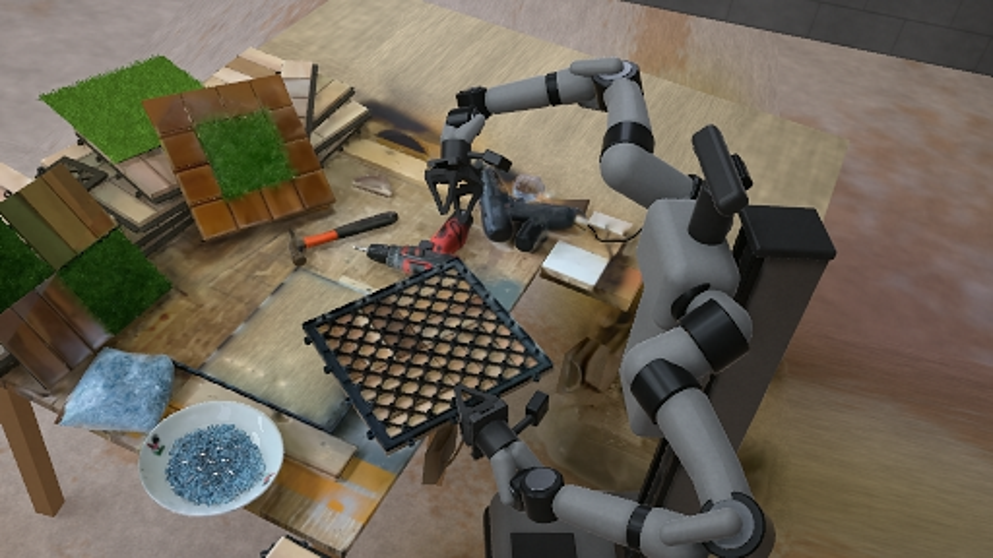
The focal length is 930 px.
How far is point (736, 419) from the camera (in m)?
1.671
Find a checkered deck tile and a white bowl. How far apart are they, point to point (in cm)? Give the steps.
Checkered deck tile: pixel (47, 208), depth ≈ 166.4 cm
White bowl: pixel (202, 419), depth ≈ 156.5 cm
Gap across the image ≈ 47.6 cm
Depth gap = 166.4 - 156.5 = 9.9 cm
Total distance = √(gap across the image² + depth gap²) = √(47.6² + 9.9²) = 48.6 cm
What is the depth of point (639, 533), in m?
1.239
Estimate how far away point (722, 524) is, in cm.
116.5
